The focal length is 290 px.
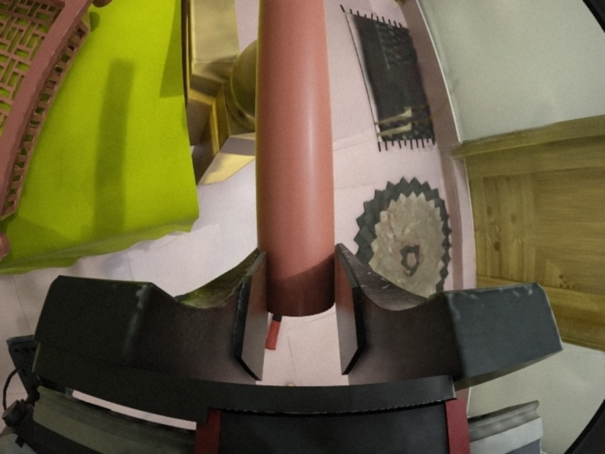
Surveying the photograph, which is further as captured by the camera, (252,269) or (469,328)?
(252,269)

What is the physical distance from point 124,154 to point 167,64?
13.5cm

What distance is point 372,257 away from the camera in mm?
1150

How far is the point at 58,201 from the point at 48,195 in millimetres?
17

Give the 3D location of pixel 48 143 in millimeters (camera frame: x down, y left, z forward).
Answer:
(-103, 314, 252)

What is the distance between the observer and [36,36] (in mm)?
201

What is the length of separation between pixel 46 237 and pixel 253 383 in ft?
1.289

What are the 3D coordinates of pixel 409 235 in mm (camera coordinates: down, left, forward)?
(37, -477, 1239)

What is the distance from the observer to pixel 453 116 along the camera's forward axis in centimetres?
116.5

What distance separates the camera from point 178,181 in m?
0.372

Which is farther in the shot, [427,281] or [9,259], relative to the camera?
[427,281]

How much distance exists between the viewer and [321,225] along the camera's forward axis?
0.122m

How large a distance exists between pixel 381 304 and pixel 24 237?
0.463 meters

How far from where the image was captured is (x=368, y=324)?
0.077 m

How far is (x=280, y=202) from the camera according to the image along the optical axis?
0.386 feet

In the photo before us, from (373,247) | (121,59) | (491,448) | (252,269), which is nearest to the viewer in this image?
(491,448)

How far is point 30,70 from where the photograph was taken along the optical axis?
0.157 metres
